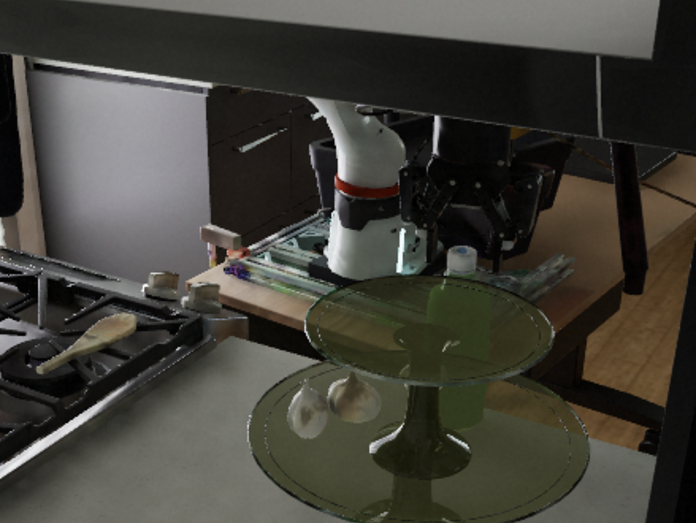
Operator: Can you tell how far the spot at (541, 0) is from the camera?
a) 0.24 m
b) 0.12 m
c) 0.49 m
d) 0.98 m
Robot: c) 0.49 m
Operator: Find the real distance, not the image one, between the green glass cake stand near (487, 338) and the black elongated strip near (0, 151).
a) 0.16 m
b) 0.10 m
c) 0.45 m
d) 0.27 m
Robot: c) 0.45 m
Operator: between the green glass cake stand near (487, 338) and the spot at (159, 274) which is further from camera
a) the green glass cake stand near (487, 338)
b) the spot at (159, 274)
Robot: b) the spot at (159, 274)
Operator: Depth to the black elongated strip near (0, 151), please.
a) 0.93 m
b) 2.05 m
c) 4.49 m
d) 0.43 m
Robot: a) 0.93 m
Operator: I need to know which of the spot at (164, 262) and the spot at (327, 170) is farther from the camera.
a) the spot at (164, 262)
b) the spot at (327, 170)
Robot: a) the spot at (164, 262)
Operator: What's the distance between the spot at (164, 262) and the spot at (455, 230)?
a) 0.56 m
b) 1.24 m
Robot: b) 1.24 m
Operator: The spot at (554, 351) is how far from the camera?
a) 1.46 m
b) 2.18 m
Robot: b) 2.18 m
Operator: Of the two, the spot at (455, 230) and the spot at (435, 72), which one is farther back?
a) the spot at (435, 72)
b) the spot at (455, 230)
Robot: b) the spot at (455, 230)
